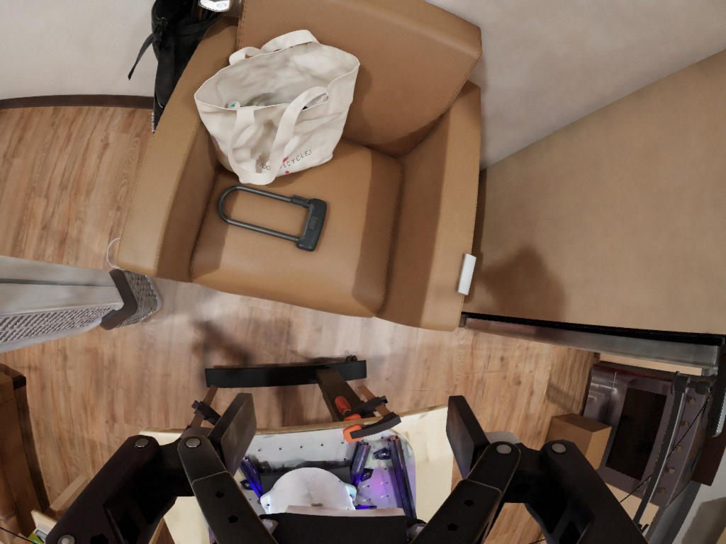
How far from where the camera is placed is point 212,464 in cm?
7.3

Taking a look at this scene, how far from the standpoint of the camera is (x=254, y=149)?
705 mm

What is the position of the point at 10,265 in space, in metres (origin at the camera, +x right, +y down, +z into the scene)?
(-0.624, -0.012, 0.305)

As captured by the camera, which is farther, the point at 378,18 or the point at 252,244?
the point at 252,244

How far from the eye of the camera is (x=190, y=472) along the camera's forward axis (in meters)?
0.067

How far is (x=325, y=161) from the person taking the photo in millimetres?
841

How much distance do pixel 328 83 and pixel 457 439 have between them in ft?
2.474

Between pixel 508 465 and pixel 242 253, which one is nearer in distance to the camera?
pixel 508 465

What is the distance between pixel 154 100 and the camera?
0.771m

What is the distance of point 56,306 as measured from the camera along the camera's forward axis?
41.3 cm

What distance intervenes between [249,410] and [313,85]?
74.9 centimetres

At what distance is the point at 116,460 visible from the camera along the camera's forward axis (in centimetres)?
6.3

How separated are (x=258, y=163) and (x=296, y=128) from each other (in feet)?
0.499

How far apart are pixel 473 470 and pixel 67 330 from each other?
101.7 centimetres

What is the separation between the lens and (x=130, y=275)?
2.993ft

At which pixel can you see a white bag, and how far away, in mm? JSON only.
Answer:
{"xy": [257, 149], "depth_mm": 700}

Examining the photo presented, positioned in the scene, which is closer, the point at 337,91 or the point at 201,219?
the point at 337,91

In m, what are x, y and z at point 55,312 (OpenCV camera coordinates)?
(-0.669, 0.089, 0.450)
